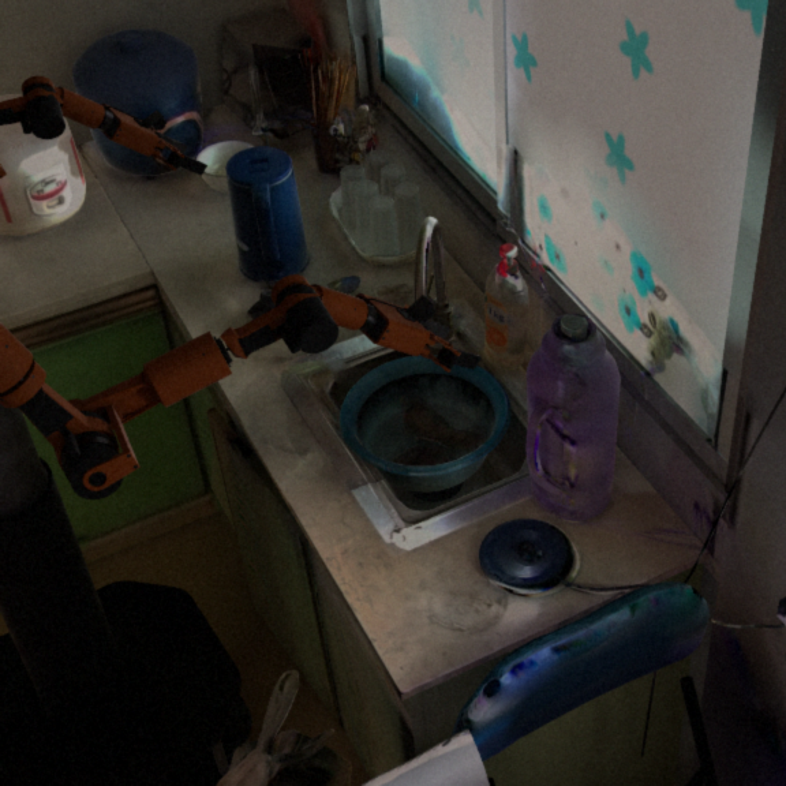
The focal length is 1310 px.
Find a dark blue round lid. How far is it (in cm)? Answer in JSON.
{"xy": [512, 549], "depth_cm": 222.1}
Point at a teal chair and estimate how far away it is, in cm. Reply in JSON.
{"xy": [607, 663], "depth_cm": 202.4}
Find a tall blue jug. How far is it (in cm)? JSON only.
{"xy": [265, 251], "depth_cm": 265.8}
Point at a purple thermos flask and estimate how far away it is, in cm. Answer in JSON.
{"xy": [565, 382], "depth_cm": 208.3}
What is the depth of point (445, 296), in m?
2.57
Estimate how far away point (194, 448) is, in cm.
317.9
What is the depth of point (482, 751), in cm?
199.1
